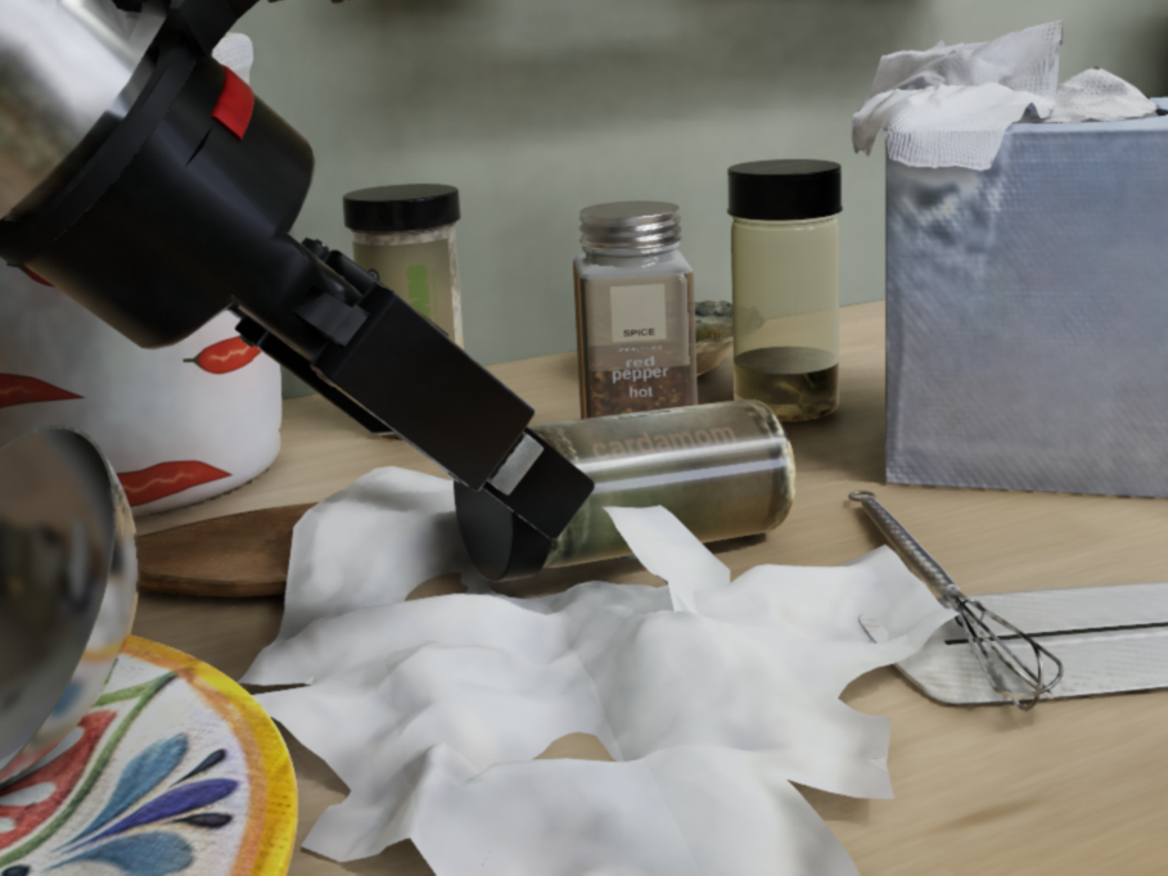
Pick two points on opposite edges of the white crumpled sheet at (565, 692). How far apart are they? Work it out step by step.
True size ≈ 17.6 cm
Endpoints: (262, 648), (889, 740)
Apparent size = √((889 − 262)² + (740 − 648)²) = 634 px
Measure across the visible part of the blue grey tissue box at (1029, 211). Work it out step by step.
True size ≈ 18.1 cm
Endpoints: (1015, 490), (1039, 24)
Apparent size = √((1039 − 1015)² + (490 − 24)²) = 467 px
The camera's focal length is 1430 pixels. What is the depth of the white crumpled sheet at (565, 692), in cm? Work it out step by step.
Distance = focal length × true size ÷ apparent size = 1430 × 17.6 ÷ 634 = 39.7 cm
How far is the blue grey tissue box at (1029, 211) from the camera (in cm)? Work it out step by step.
Distance = focal length × true size ÷ apparent size = 1430 × 18.1 ÷ 467 = 55.4 cm
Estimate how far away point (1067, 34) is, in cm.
87.1
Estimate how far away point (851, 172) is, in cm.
82.5
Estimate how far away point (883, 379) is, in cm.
68.4
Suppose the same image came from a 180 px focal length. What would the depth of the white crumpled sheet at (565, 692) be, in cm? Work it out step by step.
Distance = focal length × true size ÷ apparent size = 180 × 17.6 ÷ 634 = 5.0 cm
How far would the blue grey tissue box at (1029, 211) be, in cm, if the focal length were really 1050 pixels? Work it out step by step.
Distance = focal length × true size ÷ apparent size = 1050 × 18.1 ÷ 467 = 40.7 cm
